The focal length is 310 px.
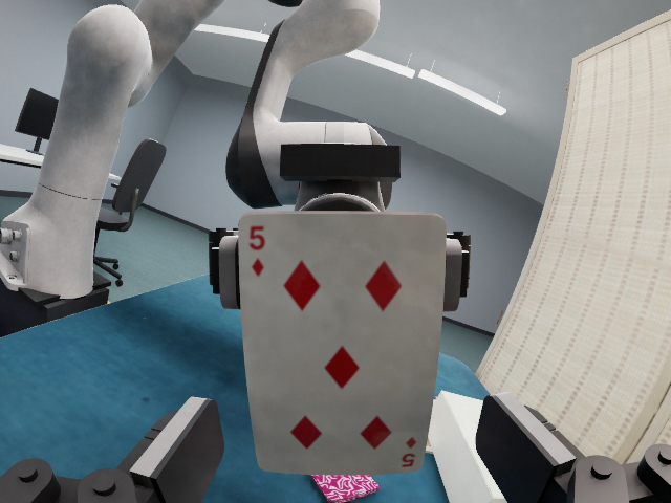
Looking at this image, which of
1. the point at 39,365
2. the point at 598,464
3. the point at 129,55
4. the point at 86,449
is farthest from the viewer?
the point at 129,55

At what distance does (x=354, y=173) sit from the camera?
227 mm

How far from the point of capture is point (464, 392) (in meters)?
0.553

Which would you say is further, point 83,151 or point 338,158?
point 83,151

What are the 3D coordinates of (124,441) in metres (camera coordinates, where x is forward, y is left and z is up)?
(0.180, 0.169, -0.153)

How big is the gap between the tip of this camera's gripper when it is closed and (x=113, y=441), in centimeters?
22.4

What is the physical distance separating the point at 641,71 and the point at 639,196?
31.4 cm

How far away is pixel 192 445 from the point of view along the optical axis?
61mm

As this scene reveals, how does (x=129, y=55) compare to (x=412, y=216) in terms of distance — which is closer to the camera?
(x=412, y=216)

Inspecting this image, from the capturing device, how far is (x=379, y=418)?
0.285ft

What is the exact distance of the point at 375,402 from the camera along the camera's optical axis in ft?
0.283

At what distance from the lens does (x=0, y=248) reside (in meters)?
0.290

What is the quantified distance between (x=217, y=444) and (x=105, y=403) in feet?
0.754

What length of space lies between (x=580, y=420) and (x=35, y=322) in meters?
0.853

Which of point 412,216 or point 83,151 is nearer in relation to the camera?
point 412,216

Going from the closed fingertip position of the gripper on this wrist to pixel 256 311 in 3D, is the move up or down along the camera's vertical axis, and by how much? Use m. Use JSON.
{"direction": "up", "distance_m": 0.035}

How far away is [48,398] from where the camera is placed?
16.7 centimetres

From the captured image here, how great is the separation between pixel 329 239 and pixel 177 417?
62 millimetres

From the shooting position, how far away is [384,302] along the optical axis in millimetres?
84

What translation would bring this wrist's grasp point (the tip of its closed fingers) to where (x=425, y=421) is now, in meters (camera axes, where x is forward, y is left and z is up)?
(0.003, -0.023, -0.002)

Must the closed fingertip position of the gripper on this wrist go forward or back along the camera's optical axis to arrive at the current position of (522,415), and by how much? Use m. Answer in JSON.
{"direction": "back", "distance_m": 0.021}

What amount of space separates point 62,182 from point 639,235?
892mm

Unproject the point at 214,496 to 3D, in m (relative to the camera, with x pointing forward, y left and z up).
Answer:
(0.173, 0.090, -0.183)

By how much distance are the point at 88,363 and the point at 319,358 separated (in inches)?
12.10

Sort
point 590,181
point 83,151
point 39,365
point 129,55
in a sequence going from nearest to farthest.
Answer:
point 39,365 → point 129,55 → point 83,151 → point 590,181

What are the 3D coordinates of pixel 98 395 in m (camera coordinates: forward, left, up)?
(0.209, 0.218, -0.132)

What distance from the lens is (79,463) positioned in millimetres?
134
